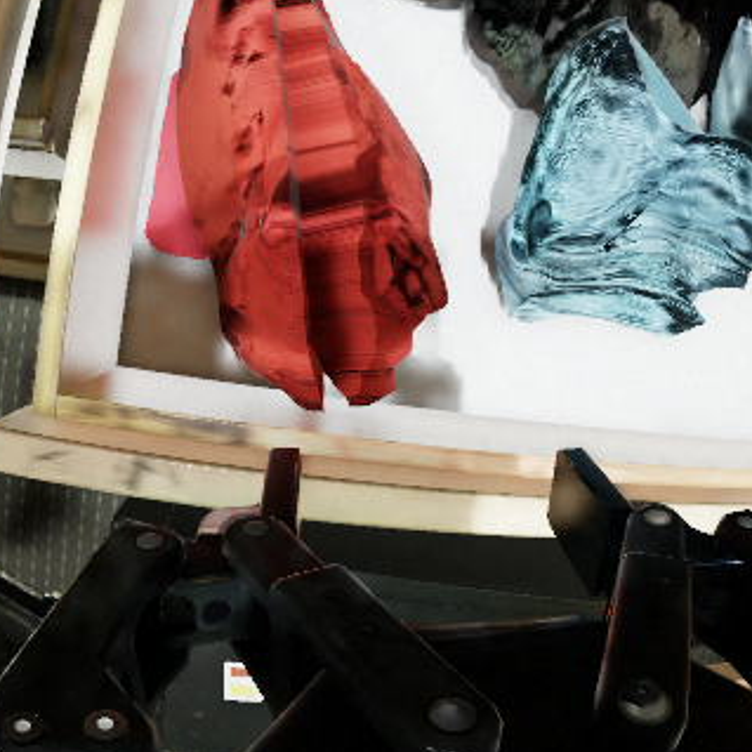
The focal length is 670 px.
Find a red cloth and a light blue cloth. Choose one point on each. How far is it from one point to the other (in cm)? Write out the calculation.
Red cloth: pixel (305, 114), depth ≈ 37.9 cm
Light blue cloth: pixel (618, 236), depth ≈ 38.2 cm
Difference in the image plane ≈ 20.5 cm
Depth difference = 38.2 - 37.9 = 0.3 cm
Straight-line distance = √(difference in the image plane² + depth difference²) = √(20.5² + 0.3²) = 20.5 cm
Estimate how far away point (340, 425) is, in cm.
34.0
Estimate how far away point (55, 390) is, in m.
0.299
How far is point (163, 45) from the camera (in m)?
0.425
